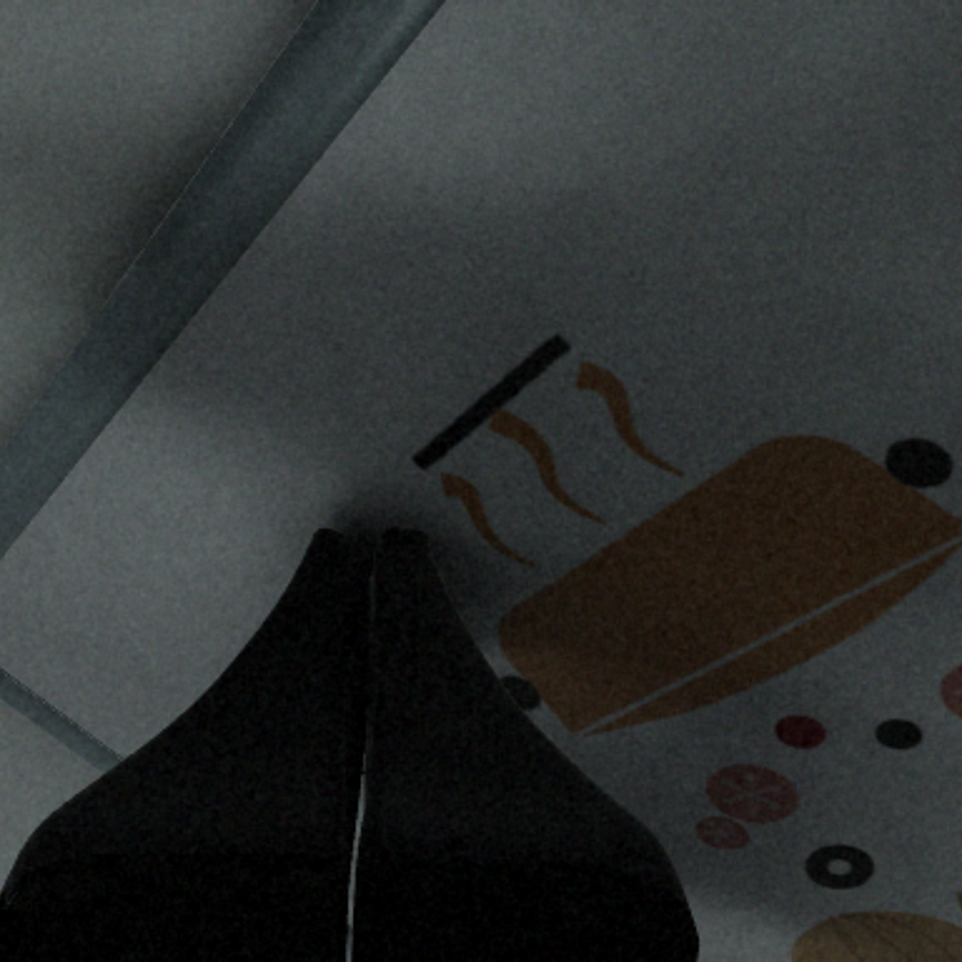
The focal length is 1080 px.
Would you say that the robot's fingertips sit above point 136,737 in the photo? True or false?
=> True.
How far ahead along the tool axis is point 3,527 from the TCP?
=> 1.8 centimetres.
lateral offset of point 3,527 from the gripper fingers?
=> Left 5.3 centimetres.
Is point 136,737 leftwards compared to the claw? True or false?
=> True.
